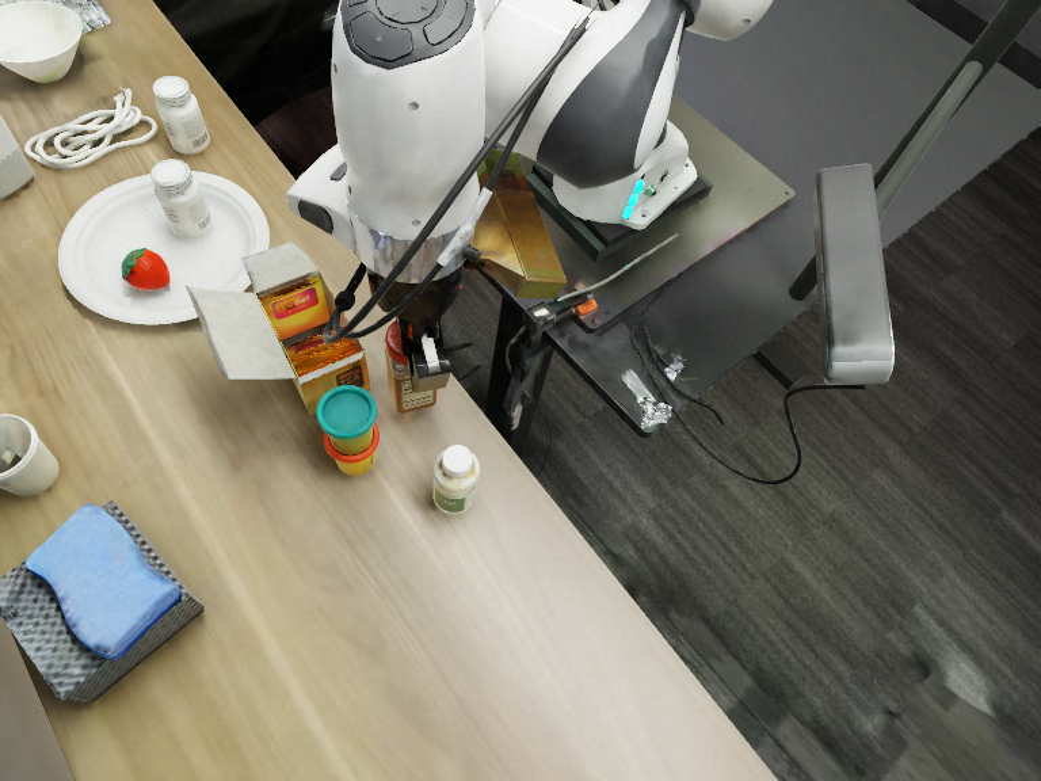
wondering how long the blue kitchen sponge is
Answer:
Estimated 4.4 inches.
Give an estimate of the distance between the open carton located at x=278, y=275 and the white pill bottle located at x=183, y=136.
Answer:
It comes to 11.6 inches.
Which of these is closer to the viewer: the open carton or the white bowl?
Answer:
The open carton is closest.
Tell me how far into the scene the red strawberry sits, measured from the camera.
Answer:
Somewhere near 28.6 inches.
